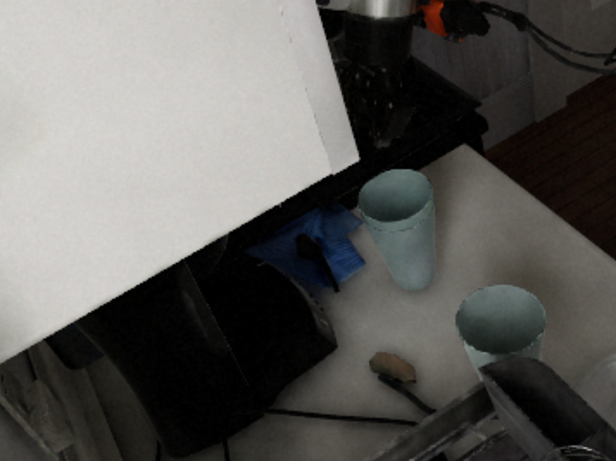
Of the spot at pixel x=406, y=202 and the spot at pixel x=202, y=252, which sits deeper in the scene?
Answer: the spot at pixel x=406, y=202
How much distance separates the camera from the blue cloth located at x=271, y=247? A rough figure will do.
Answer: 45 inches
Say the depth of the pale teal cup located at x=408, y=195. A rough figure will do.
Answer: 40 inches
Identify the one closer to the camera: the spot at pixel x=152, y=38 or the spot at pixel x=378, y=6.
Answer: the spot at pixel x=152, y=38
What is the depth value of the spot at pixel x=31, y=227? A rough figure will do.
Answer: 17 inches
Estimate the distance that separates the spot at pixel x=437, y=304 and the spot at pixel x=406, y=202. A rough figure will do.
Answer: 5 inches
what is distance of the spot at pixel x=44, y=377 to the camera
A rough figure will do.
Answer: 39 inches
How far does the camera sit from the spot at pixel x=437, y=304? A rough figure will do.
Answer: 40 inches
